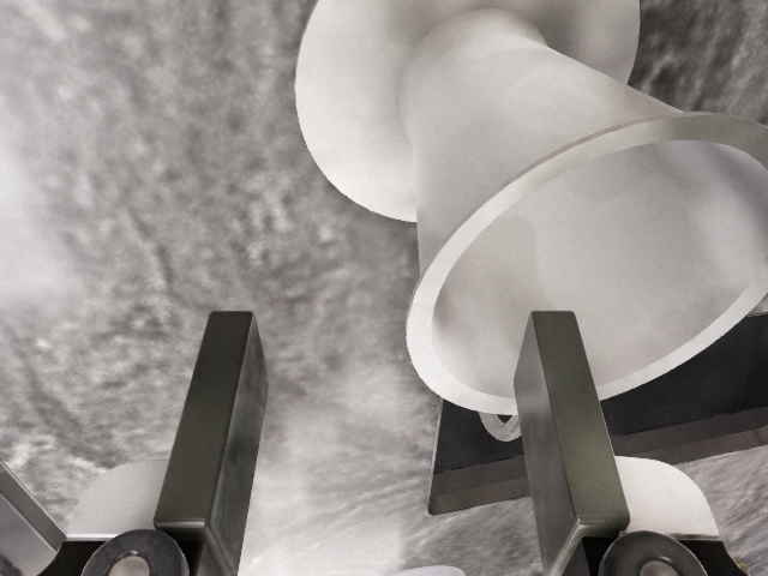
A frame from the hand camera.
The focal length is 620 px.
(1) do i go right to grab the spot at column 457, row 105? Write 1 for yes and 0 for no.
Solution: 1
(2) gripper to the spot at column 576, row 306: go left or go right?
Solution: Right
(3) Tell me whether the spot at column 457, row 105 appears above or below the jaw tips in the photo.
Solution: Above
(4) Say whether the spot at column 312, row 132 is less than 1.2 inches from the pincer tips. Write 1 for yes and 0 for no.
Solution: 0
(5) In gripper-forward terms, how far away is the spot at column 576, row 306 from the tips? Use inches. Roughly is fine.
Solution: 1 inch
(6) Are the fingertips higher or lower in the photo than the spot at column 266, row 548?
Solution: Higher
